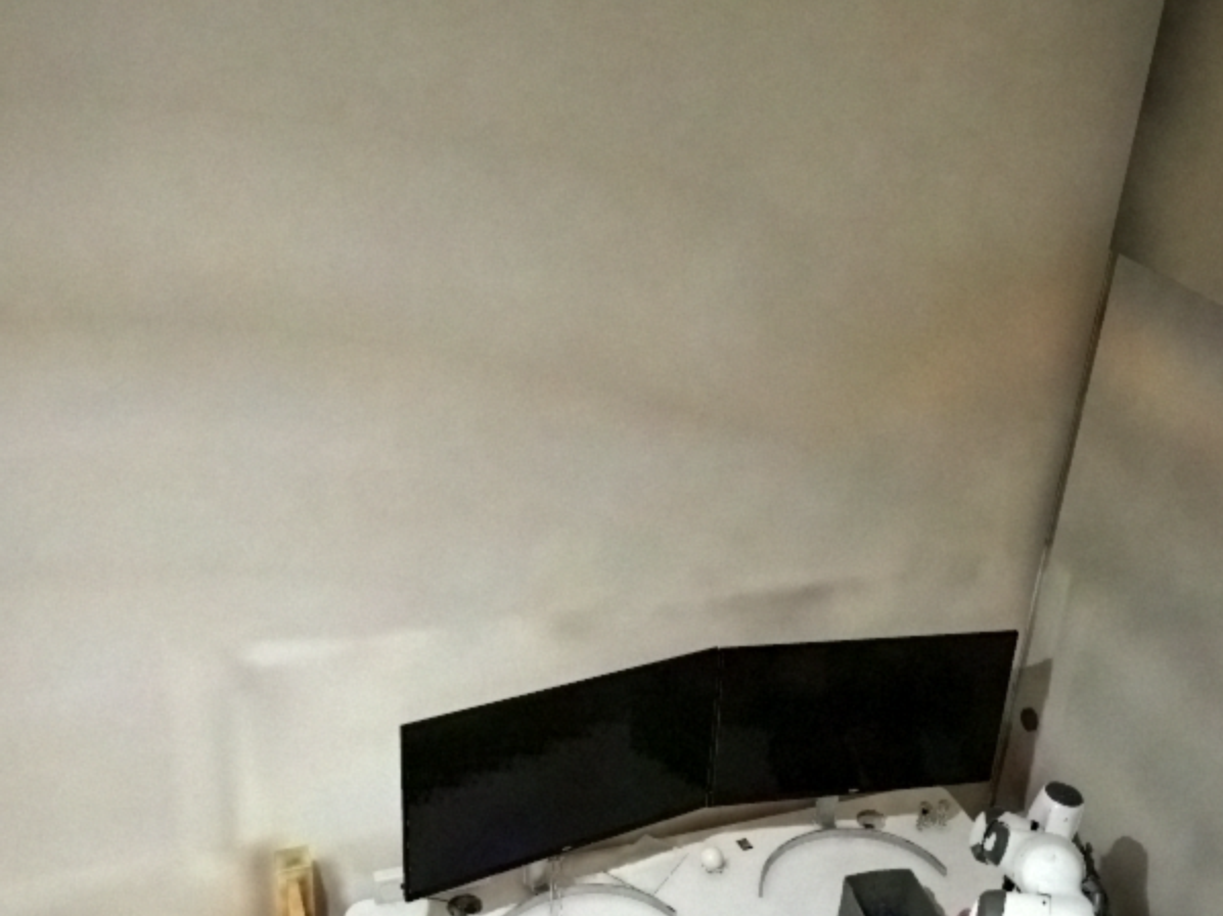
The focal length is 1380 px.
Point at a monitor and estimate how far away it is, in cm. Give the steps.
Position in the image: (798, 749)
Edge pixels: (707, 773), (993, 757)
Apparent size = sqrt((993 - 707)**2 + (773 - 757)**2) = 286 px
True size ~ 61.1 cm
Depth = focal length * true size / apparent size = 1380 * 61.1 / 286 = 294.8 cm
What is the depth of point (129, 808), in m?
2.378
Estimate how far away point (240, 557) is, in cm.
225.1
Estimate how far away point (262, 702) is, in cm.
239.1
